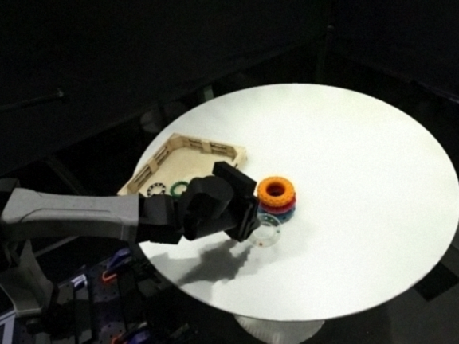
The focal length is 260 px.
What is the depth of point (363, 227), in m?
0.592
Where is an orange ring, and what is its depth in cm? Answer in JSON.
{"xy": [291, 191], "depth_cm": 61.0}
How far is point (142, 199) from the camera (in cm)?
43.7
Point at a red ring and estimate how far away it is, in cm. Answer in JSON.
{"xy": [282, 209], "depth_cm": 61.6}
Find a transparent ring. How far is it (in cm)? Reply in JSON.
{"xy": [268, 217], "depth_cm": 58.5}
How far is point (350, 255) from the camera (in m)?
0.556
